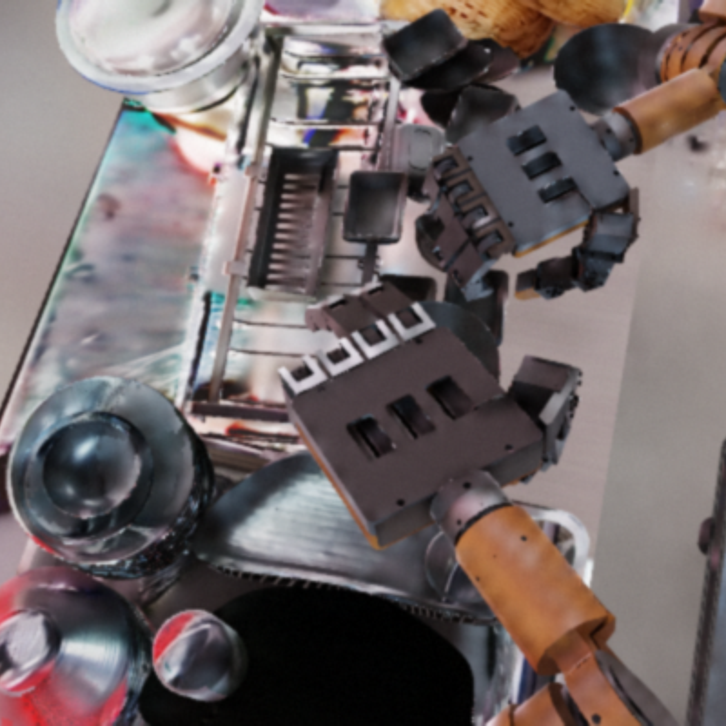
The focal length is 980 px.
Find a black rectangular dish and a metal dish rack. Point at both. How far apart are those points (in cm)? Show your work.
Black rectangular dish: pixel (421, 37), depth ≈ 122.6 cm
Metal dish rack: pixel (276, 33), depth ≈ 128.2 cm
Difference across the image ≈ 18.0 cm
Depth difference = 128.2 - 122.6 = 5.6 cm
Straight-line distance = sqrt(difference across the image^2 + depth difference^2) = sqrt(18.0^2 + 5.6^2) = 18.9 cm
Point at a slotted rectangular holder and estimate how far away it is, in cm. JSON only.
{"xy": [274, 274], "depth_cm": 119.6}
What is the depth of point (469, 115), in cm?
119.9
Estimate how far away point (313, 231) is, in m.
1.207
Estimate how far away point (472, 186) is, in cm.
93.7
